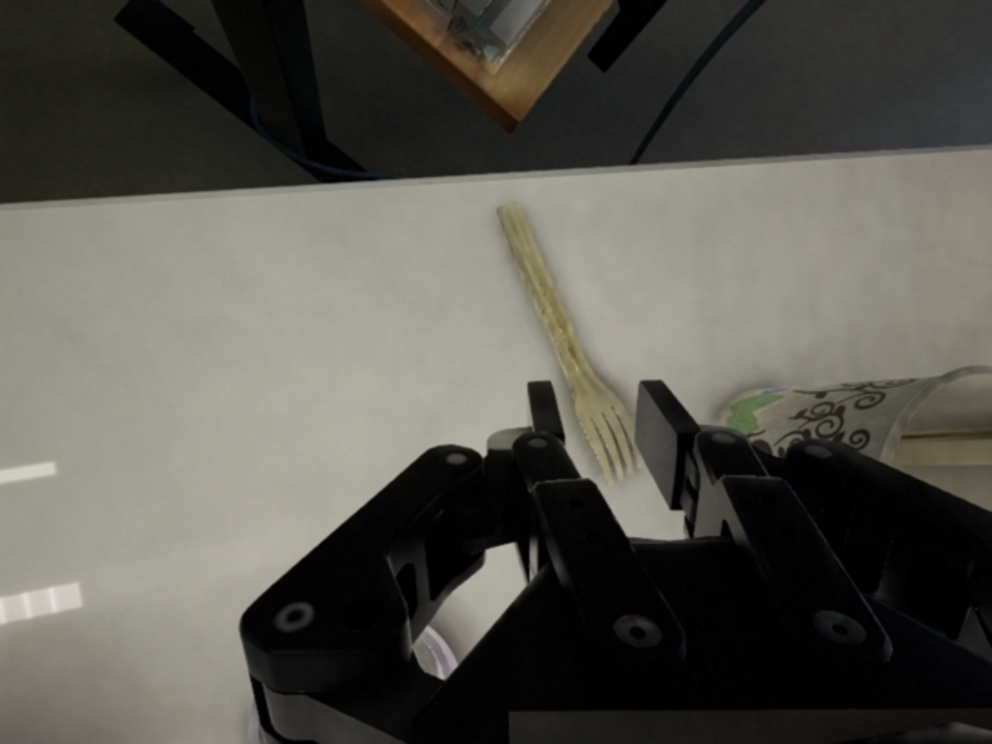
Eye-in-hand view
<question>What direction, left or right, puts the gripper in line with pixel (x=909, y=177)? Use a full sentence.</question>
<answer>In this image, pixel (x=909, y=177) sits on the gripper's right.</answer>
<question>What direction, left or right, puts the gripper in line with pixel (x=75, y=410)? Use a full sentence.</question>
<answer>In this image, pixel (x=75, y=410) sits on the gripper's left.</answer>
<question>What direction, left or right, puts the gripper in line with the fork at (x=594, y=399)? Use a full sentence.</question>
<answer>In this image, the fork at (x=594, y=399) sits on the gripper's right.</answer>
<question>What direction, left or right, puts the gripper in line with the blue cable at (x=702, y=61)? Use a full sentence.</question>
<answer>In this image, the blue cable at (x=702, y=61) sits on the gripper's right.</answer>
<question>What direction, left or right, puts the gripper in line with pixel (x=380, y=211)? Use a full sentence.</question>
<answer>In this image, pixel (x=380, y=211) sits on the gripper's left.</answer>
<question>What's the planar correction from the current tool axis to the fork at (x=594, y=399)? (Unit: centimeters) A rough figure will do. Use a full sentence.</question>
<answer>Aligning the claw with the fork at (x=594, y=399) in the gripper's frame takes 2 cm to the right and 4 cm down.</answer>
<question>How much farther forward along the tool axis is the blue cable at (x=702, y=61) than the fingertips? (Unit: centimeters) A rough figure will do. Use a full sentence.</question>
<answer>The blue cable at (x=702, y=61) lies ahead of the gripper tips, along the gripper axis, by 37 cm.</answer>
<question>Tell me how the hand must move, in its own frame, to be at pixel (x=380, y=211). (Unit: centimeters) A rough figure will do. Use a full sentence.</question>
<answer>In the gripper's frame, the offset from the fingertips to pixel (x=380, y=211) is 8 cm to the left, 5 cm up and 11 cm forward.</answer>
